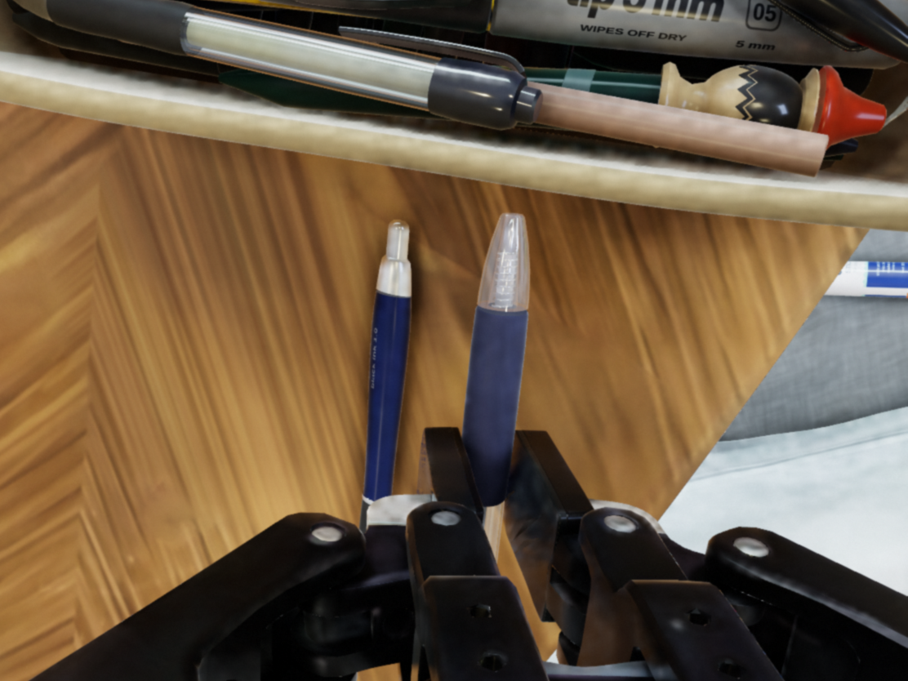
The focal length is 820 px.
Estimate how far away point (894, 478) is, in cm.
55.4
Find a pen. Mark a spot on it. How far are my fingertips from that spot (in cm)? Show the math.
Where the fingertips would meet: pixel (479, 472), depth ≈ 17.0 cm
Pen: pixel (487, 433), depth ≈ 15.6 cm
Forward = object depth − fingertip depth = 15.6 − 17.0 = -1.4 cm
Right of the fingertips ≈ 0.0 cm
Down from the fingertips ≈ -0.8 cm
Straight-line distance = √(forward² + right² + down²) = √((-1.4)² + 0.0² + (-0.8)²) = 1.6 cm
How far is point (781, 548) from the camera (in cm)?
12.1
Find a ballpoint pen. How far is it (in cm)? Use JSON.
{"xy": [390, 340], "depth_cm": 24.4}
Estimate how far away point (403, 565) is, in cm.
12.2
